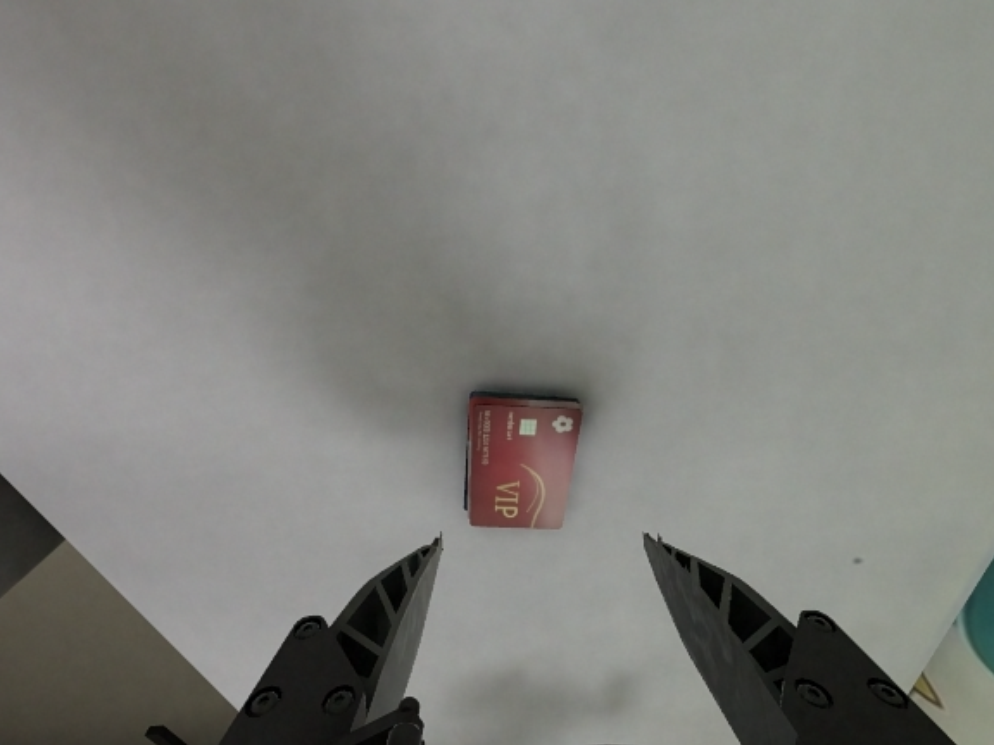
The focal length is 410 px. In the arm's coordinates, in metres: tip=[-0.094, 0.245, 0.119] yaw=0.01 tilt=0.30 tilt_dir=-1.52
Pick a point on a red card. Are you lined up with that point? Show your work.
Red card: pixel (523, 447)
Spot straight below the gripper: (534, 436)
Offset right in the picture ≈ -0.005 m
Offset up in the picture ≈ -0.007 m
Picture right, in the arm's axes = (cos(yaw), sin(yaw)) = (cos(0.01), sin(0.01)) = (1.000, 0.010)
Picture up, in the arm's axes = (-sin(yaw), cos(yaw)) = (-0.010, 1.000)
Move = offset right × picture right + offset up × picture up = -0.005 × (1.000, 0.010) + (-0.007) × (-0.010, 1.000) = (-0.005, -0.007) m
New position = tip + move = (-0.094, 0.245) + (-0.005, -0.007) = (-0.099, 0.238) m
Length of the move = √((-0.005)² + (-0.007)²) = 0.009 m
Lined up (within 0.02 m)? 0.009 < 0.02, so yes
